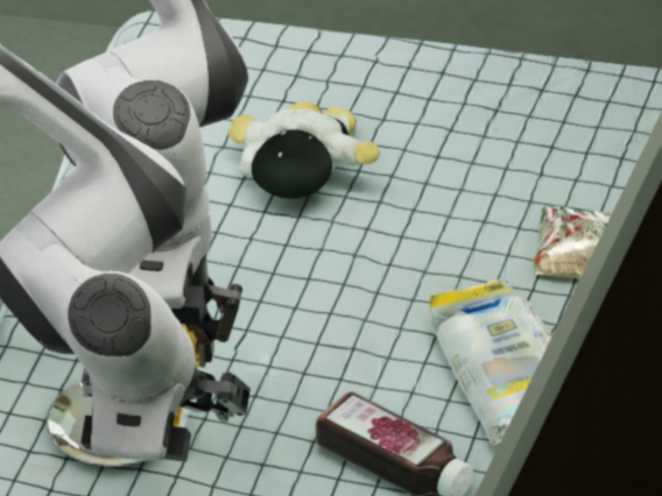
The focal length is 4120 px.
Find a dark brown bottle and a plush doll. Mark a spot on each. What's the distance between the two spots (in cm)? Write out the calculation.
Dark brown bottle: at (407, 459), depth ≈ 386.4 cm
Plush doll: at (279, 148), depth ≈ 418.8 cm
Offset in the image plane ≈ 31.3 cm
Depth offset = 418.8 − 386.4 = 32.4 cm
Straight-line distance = √(offset in the image plane² + depth offset²) = √(31.3² + 32.4²) = 45.0 cm
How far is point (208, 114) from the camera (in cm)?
375.6
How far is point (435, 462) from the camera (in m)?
3.86
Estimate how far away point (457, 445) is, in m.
3.93
